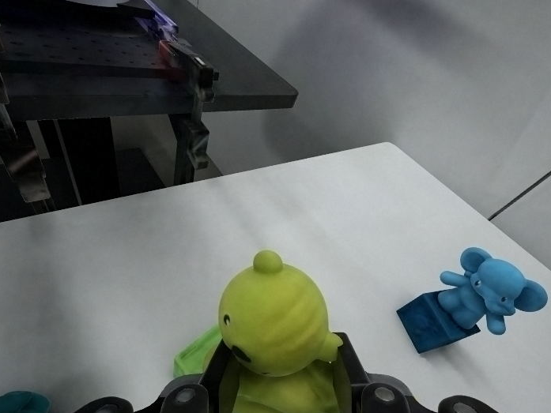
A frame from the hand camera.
Would the light blue toy at column 496, row 290 be more than 15 cm from the camera in this shot?
yes

Checking: how far is the yellow toy at column 269, row 397 from the blue block at column 432, row 332, in centimeters?
about 27 cm

For my depth test, please say which of the yellow toy at column 269, row 397 and the blue block at column 432, row 332 is the farther object.
the blue block

Compute the depth of the spot at pixel column 522, row 193 in camera coordinates. (in centimeters)
about 54 cm

Guess how far the spot at pixel column 447, row 209 is from the lens. (in centimeters)
about 57 cm

Estimate the camera's range to the spot at pixel column 128, row 110. (in centimeters)
about 32 cm

Need depth of the spot at pixel column 36, row 407 from the camera. (in centimeters)
about 17 cm

How far does the spot at pixel column 527, row 64 lie from the point of view of this shot, in centimeters?
about 49 cm

